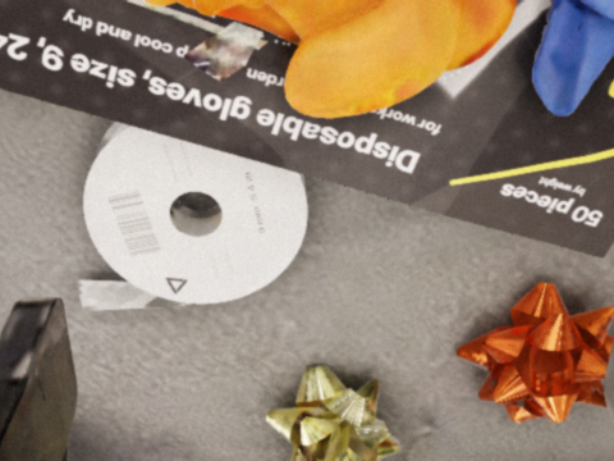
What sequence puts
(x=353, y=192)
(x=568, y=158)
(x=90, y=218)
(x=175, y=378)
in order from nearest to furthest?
(x=568, y=158), (x=90, y=218), (x=353, y=192), (x=175, y=378)

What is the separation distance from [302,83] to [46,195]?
14.3cm

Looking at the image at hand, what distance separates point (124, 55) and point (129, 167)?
0.07 m

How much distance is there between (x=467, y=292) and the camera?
1.126 ft

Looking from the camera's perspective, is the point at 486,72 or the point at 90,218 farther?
the point at 90,218

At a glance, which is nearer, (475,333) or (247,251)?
(247,251)

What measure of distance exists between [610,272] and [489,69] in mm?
149

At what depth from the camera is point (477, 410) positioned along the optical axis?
380 millimetres

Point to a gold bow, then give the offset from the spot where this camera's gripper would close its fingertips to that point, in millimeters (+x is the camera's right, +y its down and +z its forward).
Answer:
[321,398], offset (1, 63, 217)

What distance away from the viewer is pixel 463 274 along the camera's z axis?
338 mm

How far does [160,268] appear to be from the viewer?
12.10 inches

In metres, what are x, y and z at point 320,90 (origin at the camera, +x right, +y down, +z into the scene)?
(0.004, -0.037, 0.213)

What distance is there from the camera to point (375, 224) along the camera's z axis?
0.32m

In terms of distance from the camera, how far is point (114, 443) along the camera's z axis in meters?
0.39

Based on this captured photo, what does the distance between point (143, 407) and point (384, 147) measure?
19.7cm

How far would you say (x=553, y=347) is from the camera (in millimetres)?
327

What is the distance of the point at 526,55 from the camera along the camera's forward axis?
22.5 centimetres

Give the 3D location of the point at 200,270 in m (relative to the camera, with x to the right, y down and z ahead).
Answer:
(-0.041, 0.016, 0.309)

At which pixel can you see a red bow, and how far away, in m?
(553,341), 0.327 m
